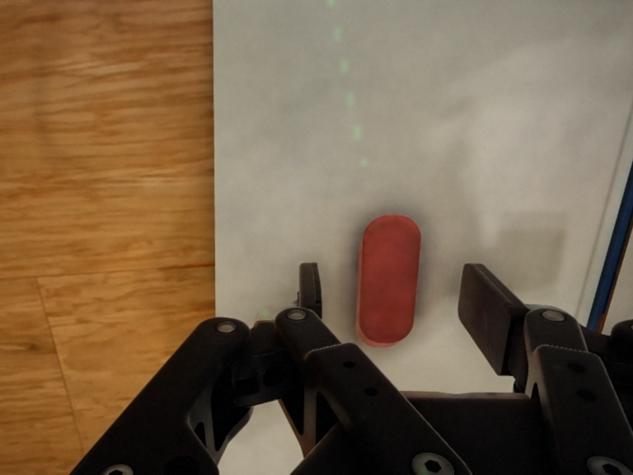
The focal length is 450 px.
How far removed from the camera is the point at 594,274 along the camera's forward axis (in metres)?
0.185

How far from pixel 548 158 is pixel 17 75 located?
21.3cm

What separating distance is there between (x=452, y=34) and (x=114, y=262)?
0.562ft

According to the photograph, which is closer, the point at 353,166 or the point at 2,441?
the point at 353,166

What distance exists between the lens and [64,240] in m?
0.204

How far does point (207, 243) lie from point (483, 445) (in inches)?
6.00

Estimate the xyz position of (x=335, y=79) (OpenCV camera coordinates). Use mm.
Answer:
(6, -55, 158)

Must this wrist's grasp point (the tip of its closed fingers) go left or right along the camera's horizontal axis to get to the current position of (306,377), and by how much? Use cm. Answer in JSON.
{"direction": "left", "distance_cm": 2.8}

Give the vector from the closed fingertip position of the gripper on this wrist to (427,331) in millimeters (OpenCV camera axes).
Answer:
(20, 21, 20)

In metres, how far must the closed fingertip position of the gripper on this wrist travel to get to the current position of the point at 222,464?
0.120

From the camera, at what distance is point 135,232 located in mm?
204

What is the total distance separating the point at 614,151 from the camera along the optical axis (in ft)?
0.557

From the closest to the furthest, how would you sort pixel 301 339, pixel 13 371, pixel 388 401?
pixel 388 401
pixel 301 339
pixel 13 371

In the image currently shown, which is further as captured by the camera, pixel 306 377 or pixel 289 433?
pixel 289 433

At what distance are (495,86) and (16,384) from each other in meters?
0.266

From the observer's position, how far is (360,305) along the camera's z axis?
174 millimetres

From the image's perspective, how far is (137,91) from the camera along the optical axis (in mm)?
185

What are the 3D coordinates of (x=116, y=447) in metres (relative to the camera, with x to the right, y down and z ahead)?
(-0.034, 0.036, 0.074)

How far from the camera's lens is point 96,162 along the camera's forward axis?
193mm

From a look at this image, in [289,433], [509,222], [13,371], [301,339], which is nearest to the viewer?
[301,339]

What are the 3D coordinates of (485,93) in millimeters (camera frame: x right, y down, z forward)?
(58, -50, 162)

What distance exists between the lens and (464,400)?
9.3 cm

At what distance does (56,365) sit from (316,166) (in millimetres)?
174

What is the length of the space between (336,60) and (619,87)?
9.6 centimetres

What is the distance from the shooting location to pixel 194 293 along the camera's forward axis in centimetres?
21.5

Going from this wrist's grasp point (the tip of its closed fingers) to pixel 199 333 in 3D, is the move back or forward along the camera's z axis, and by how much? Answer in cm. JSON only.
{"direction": "back", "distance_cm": 6.0}
